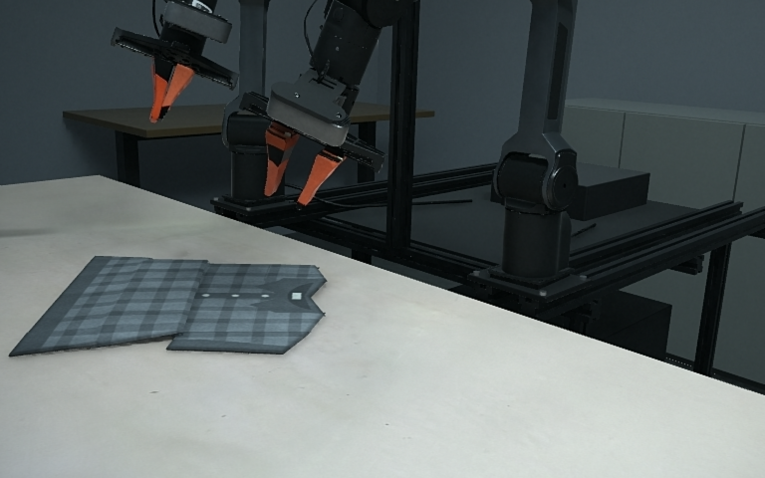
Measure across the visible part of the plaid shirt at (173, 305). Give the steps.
Real size ≈ 30.9 cm
Opposite edges: (50, 306), (315, 304)
Size in pixels = √((315 − 50)² + (306 − 304)²) = 265 px
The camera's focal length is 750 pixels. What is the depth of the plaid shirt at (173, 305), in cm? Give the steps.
Depth = focal length × real size / size in pixels = 750 × 30.9 / 265 = 87.5 cm
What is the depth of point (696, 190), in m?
2.435
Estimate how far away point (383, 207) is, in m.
1.528
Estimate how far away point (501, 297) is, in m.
1.003
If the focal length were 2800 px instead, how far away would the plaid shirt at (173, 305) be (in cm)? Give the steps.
Depth = focal length × real size / size in pixels = 2800 × 30.9 / 265 = 326.5 cm
